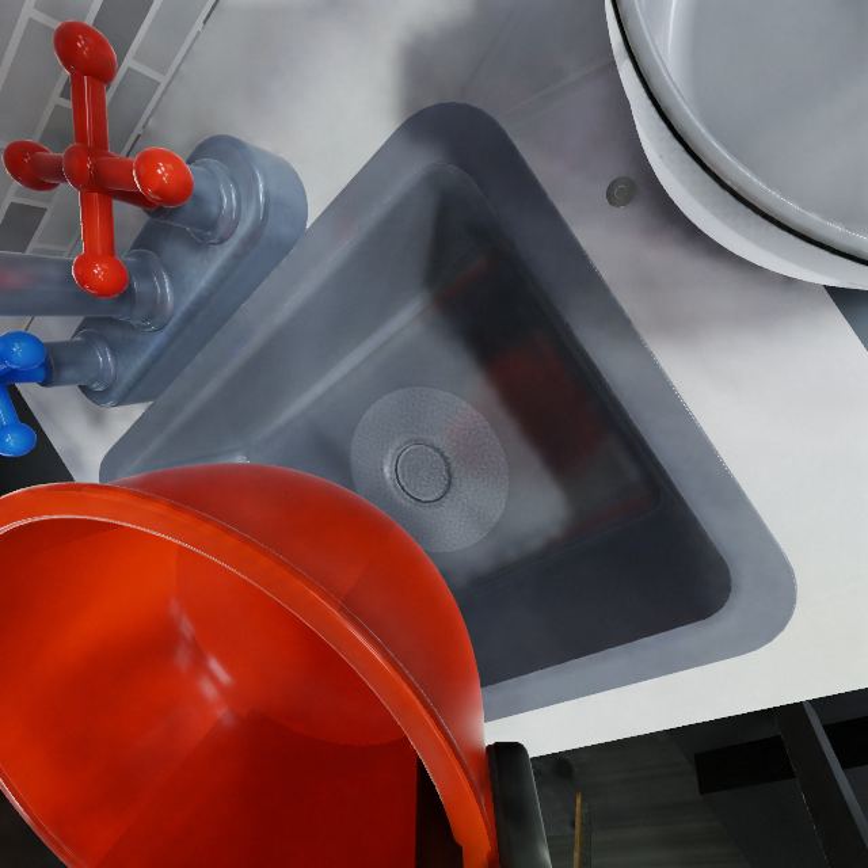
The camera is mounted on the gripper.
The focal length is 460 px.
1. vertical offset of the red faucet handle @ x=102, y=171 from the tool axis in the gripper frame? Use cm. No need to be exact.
Shift 11 centimeters up.
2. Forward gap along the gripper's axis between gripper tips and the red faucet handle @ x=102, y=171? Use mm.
59 millimeters.
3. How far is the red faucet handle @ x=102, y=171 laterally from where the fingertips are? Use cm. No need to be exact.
That's 8 centimeters left.
